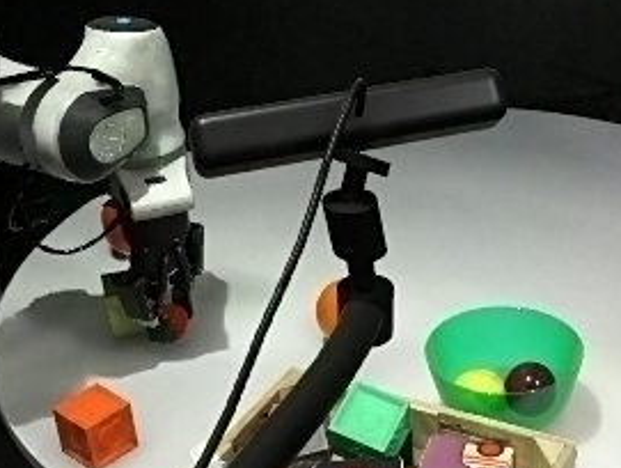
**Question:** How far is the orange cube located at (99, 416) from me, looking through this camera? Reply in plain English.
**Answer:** Depth: 122 cm.

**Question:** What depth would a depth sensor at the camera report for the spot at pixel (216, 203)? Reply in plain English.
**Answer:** It's 171 cm away.

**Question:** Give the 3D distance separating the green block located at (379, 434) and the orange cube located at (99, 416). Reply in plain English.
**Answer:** They're about 29 cm apart.

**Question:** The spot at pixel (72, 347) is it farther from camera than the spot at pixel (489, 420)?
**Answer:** Yes.

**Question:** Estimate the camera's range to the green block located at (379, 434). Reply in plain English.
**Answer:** Roughly 109 cm from the viewpoint.

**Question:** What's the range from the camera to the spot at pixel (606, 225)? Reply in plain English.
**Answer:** About 157 cm from the camera.

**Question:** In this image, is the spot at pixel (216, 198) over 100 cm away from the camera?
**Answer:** Yes.

